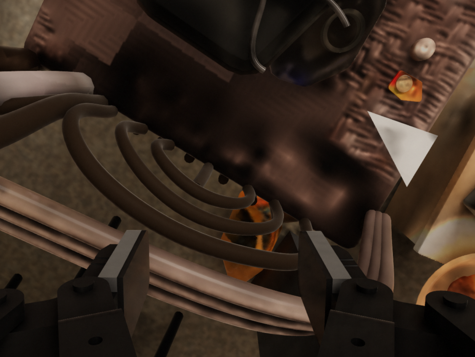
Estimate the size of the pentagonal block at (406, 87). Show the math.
True size ≈ 4.1 cm
Opposite edges: (392, 79), (421, 96)
Size in the image = √((421 − 392)² + (96 − 79)²) = 34 px
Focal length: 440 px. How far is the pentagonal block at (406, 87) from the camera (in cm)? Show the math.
Depth = focal length × true size ÷ size in the image = 440 × 4.1 ÷ 34 = 53.1 cm
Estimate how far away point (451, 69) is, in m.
0.51
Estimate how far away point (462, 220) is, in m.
0.69
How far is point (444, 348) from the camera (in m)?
0.10
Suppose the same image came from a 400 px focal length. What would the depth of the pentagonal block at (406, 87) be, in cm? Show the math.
Depth = focal length × true size ÷ size in the image = 400 × 4.1 ÷ 34 = 48.2 cm
